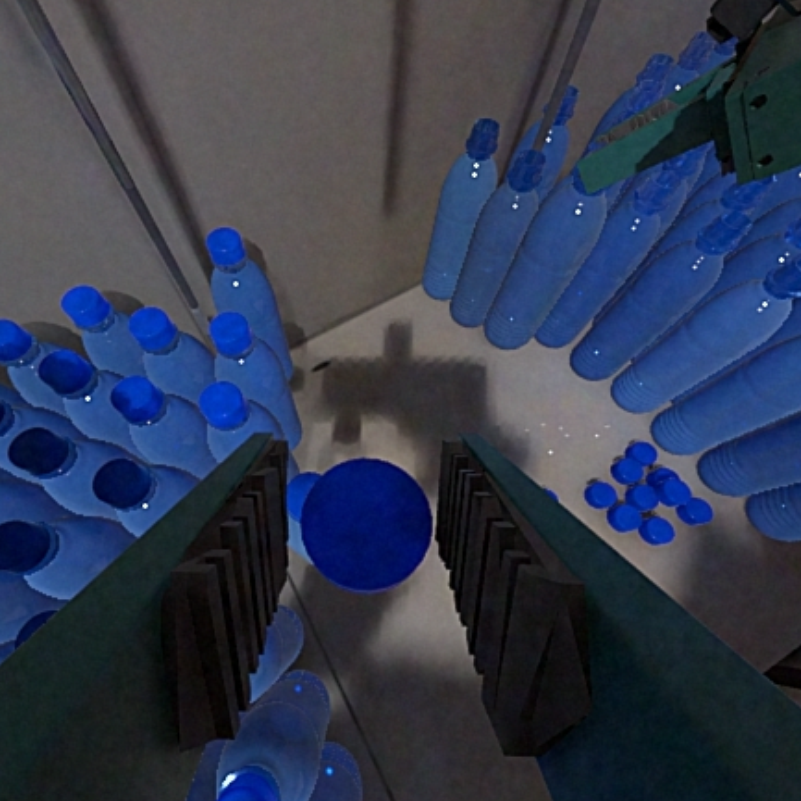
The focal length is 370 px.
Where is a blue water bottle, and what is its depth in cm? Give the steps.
Pixel: (546, 254)
Opposite edges: (497, 347), (586, 192)
Apparent size = √((586 - 497)² + (347 - 192)²) = 179 px
True size ≈ 16.5 cm
Depth = focal length × true size / apparent size = 370 × 16.5 / 179 = 34.1 cm
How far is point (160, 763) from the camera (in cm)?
3.3
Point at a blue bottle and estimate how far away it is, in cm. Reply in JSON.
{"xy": [770, 452], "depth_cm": 34.6}
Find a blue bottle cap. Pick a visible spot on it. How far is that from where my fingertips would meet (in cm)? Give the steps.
Where the fingertips would meet: at (365, 491), depth ≈ 7.8 cm
Blue bottle cap: at (357, 552), depth ≈ 7.4 cm
Forward = object depth - fingertip depth = 7.4 - 7.8 = -0.4 cm
Right of the fingertips ≈ -0.2 cm
Down from the fingertips ≈ 1.2 cm
Straight-line distance = √(forward² + right² + down²) = √((-0.4)² + (-0.2)² + 1.2²) = 1.3 cm
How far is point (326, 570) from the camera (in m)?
0.073
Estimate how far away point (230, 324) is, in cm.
26.3
